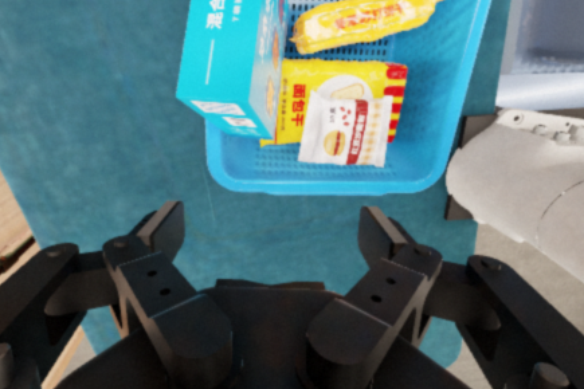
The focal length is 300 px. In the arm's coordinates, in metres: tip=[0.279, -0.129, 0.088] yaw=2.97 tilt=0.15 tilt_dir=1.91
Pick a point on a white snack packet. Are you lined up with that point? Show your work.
White snack packet: at (355, 138)
Where the gripper would land: (261, 131)
Offset right in the image ≈ 0.106 m
Offset up in the image ≈ -0.018 m
Image right, in the arm's axes = (cos(yaw), sin(yaw)) = (cos(2.97), sin(2.97)) = (-0.985, 0.171)
Image up, in the arm's axes = (-sin(yaw), cos(yaw)) = (-0.171, -0.985)
Move = offset right · image right + offset up · image up = 0.106 · (-0.985, 0.171) + (-0.018) · (-0.171, -0.985) = (-0.101, 0.036) m
Goal = tip + move = (0.279, -0.129) + (-0.101, 0.036) = (0.178, -0.093) m
Distance to move = √((-0.101)² + 0.036²) = 0.107 m
Lined up (within 0.02 m)? 0.107 ≥ 0.02, so no
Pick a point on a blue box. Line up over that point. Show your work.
Blue box: at (235, 47)
Where the gripper would land: (261, 131)
Offset right in the image ≈ -0.020 m
Offset up in the image ≈ 0.078 m
Image right, in the arm's axes = (cos(yaw), sin(yaw)) = (cos(2.97), sin(2.97)) = (-0.985, 0.171)
Image up, in the arm's axes = (-sin(yaw), cos(yaw)) = (-0.171, -0.985)
Move = offset right · image right + offset up · image up = -0.020 · (-0.985, 0.171) + 0.078 · (-0.171, -0.985) = (0.006, -0.080) m
Goal = tip + move = (0.279, -0.129) + (0.006, -0.080) = (0.285, -0.209) m
Distance to move = √(0.006² + (-0.080)²) = 0.080 m
Lined up before moving (within 0.02 m)? 0.080 ≥ 0.02, so no
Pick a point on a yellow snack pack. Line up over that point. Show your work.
Yellow snack pack: at (330, 26)
Where the gripper would land: (261, 131)
Offset right in the image ≈ 0.067 m
Offset up in the image ≈ 0.096 m
Image right, in the arm's axes = (cos(yaw), sin(yaw)) = (cos(2.97), sin(2.97)) = (-0.985, 0.171)
Image up, in the arm's axes = (-sin(yaw), cos(yaw)) = (-0.171, -0.985)
Move = offset right · image right + offset up · image up = 0.067 · (-0.985, 0.171) + 0.096 · (-0.171, -0.985) = (-0.082, -0.083) m
Goal = tip + move = (0.279, -0.129) + (-0.082, -0.083) = (0.197, -0.212) m
Distance to move = √((-0.082)² + (-0.083)²) = 0.117 m
Lined up before moving (within 0.02 m)? 0.117 ≥ 0.02, so no
